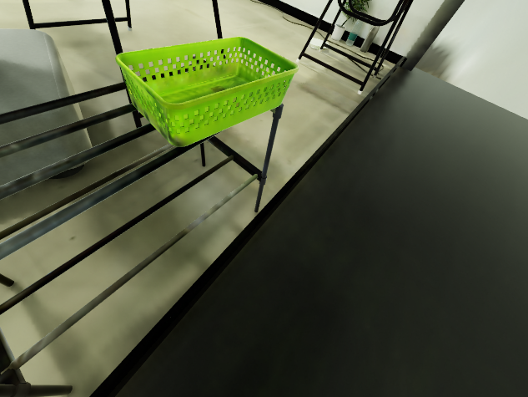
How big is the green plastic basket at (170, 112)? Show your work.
Physical size: about 27.2 cm
Edges: (131, 102), (291, 80)
Size in pixels = sqrt((291 - 131)^2 + (102 - 80)^2) = 162 px
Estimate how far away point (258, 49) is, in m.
0.453
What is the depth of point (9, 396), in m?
0.287
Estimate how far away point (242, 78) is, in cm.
50.8
